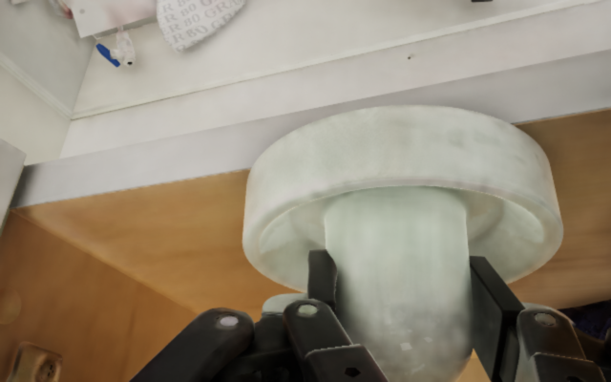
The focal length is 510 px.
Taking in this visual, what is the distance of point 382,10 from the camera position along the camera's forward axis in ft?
1.962

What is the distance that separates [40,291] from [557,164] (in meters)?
0.194

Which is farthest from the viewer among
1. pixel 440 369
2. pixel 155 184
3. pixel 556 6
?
pixel 556 6

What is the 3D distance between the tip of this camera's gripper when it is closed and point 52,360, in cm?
13.8

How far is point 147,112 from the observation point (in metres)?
0.670

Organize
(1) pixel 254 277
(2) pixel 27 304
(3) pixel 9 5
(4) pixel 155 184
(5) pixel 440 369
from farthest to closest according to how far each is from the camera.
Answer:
1. (3) pixel 9 5
2. (1) pixel 254 277
3. (2) pixel 27 304
4. (4) pixel 155 184
5. (5) pixel 440 369

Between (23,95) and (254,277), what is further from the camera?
(23,95)

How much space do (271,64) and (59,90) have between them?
30.2 centimetres

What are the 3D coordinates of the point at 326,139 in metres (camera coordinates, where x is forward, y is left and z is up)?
(0.134, -0.006, 0.013)

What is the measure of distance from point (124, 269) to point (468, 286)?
6.59 inches

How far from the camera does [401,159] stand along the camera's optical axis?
12.4 centimetres

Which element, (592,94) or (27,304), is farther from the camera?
(27,304)

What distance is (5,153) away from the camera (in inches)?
7.46

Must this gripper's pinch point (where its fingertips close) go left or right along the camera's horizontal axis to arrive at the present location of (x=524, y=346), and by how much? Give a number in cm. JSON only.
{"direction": "right", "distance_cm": 1.9}

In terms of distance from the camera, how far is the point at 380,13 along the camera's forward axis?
597mm

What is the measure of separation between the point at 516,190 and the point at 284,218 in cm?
7.4

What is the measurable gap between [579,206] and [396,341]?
3.59 inches

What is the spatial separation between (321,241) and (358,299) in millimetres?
52

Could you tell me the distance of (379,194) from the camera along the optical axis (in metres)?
0.151

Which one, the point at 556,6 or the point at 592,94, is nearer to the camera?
the point at 592,94

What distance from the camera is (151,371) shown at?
0.317ft

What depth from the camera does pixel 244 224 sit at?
15.5 centimetres

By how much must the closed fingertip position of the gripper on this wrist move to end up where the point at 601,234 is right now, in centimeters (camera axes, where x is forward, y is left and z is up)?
(2.6, -8.5, 1.2)

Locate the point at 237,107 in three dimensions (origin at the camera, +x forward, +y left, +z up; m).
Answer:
(0.617, 0.083, 0.102)

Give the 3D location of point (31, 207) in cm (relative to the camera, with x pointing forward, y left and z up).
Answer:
(19.1, 10.3, -0.6)

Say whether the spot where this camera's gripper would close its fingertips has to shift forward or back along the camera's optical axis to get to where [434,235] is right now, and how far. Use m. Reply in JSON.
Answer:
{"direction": "back", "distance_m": 0.024}

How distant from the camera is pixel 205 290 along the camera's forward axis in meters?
0.269
